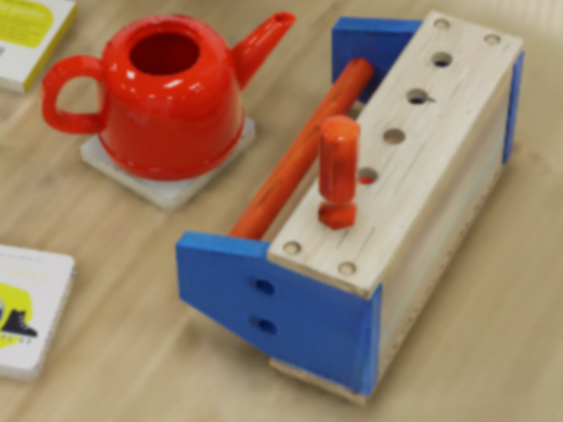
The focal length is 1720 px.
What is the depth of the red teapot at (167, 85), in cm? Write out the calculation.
Actual span: about 12.2 cm
Endpoints: (166, 13), (169, 182)
Apparent span = sqrt((169 - 166)^2 + (182 - 13)^2) = 169 px
Depth = focal length * actual span / apparent span = 1720 * 12.2 / 169 = 124.2 cm
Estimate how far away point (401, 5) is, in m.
1.391
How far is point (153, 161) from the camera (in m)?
1.232
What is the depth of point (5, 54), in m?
1.350
